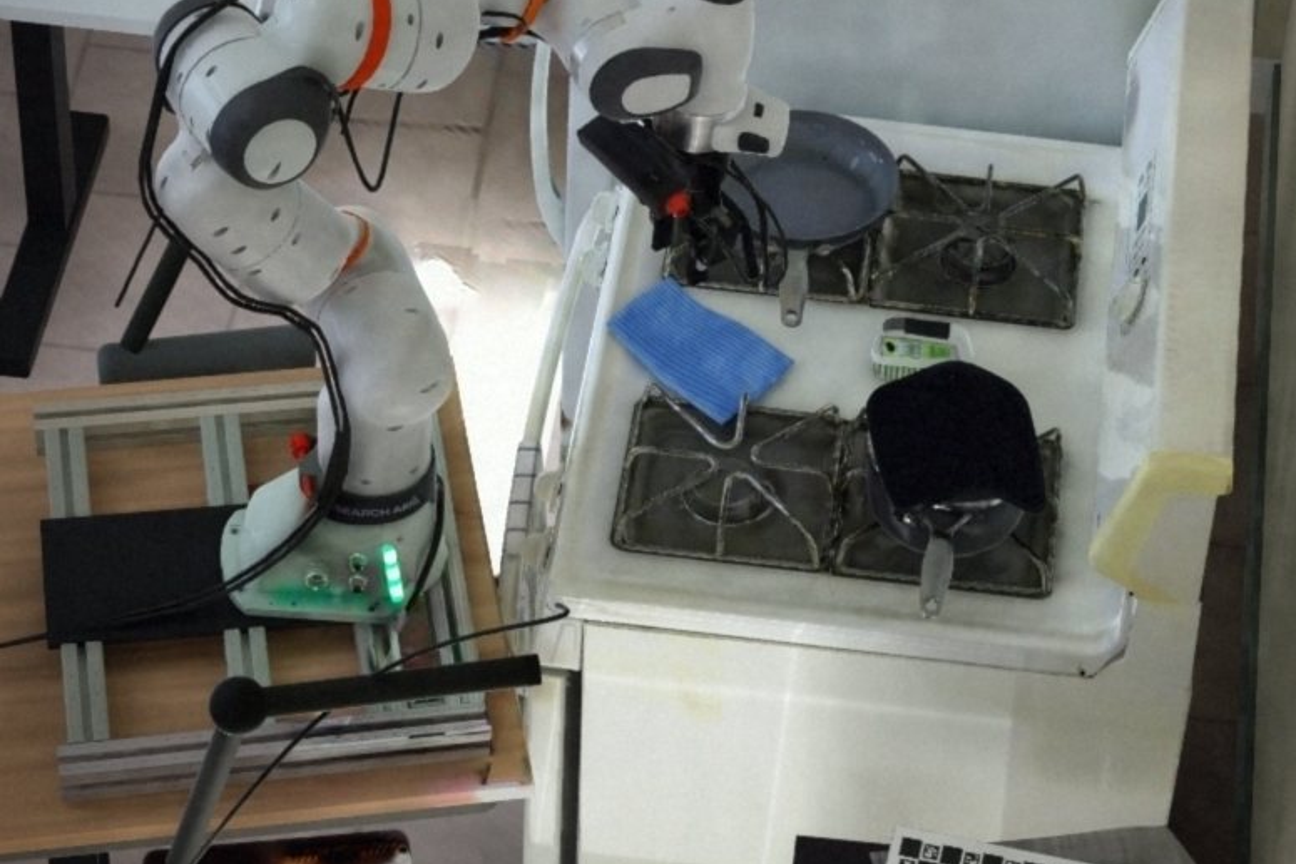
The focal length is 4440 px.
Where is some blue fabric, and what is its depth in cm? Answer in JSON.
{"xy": [731, 351], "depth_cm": 461.9}
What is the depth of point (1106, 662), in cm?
435.8
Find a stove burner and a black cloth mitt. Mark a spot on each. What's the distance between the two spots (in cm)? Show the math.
Stove burner: pixel (1072, 316), depth ≈ 467.8 cm
Black cloth mitt: pixel (954, 403), depth ≈ 433.7 cm
Offset across the image ≈ 16.1 cm
Depth offset = 467.8 - 433.7 = 34.1 cm
Straight-line distance = √(offset across the image² + depth offset²) = √(16.1² + 34.1²) = 37.7 cm
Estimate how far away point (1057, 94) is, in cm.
488.3
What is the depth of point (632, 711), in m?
4.463
